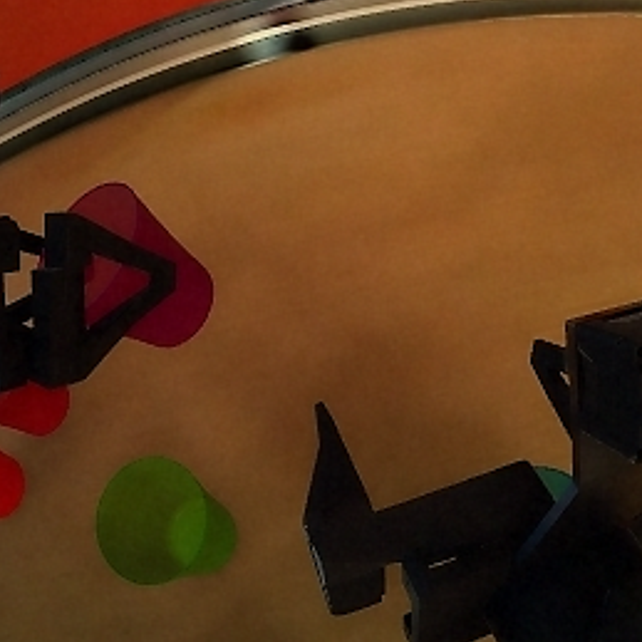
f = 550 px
Operator: Is the green plastic cup at 152,516 at less than 200 millimeters from the camera? (Y/N)
Robot: N
Operator: Is the spot at pixel 50,365 at less than 100 millimeters from the camera? (Y/N)
Robot: N
Operator: Is the spot at pixel 586,162 at less than 900 millimeters from the camera? (Y/N)
Robot: Y
Operator: Is the spot at pixel 519,482 at less than 300 millimeters from the camera? (Y/N)
Robot: Y
